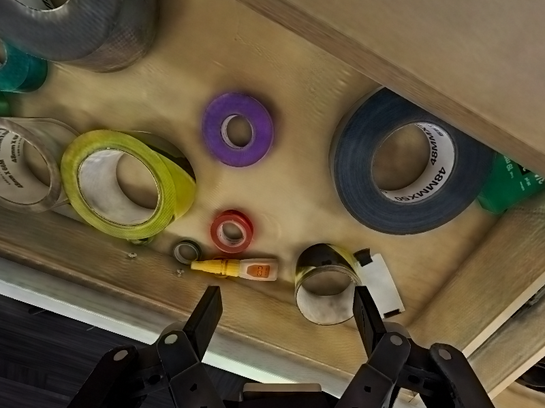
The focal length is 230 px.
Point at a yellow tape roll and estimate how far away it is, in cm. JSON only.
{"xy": [83, 178], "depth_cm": 23.8}
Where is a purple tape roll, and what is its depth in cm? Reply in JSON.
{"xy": [218, 145], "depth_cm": 24.9}
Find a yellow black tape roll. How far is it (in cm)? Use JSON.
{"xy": [315, 260], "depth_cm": 27.7}
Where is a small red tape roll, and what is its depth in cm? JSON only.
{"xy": [241, 224], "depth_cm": 28.1}
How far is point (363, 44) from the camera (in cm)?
10.5
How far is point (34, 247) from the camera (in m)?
0.242
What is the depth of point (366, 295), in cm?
13.7
